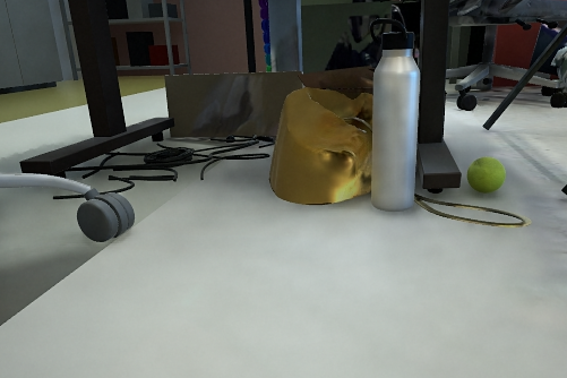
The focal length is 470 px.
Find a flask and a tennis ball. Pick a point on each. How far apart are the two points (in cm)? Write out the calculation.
Flask: at (394, 62), depth ~ 69.3 cm
Tennis ball: at (483, 168), depth ~ 81.0 cm
Gap across the image ~ 23.1 cm
Depth gap = 81.0 - 69.3 = 11.7 cm
Distance = sqrt(gap across the image**2 + depth gap**2) = sqrt(23.1**2 + 11.7**2) = 25.9 cm
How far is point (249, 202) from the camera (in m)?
0.842
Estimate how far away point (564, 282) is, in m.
0.532
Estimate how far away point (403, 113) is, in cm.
70.9
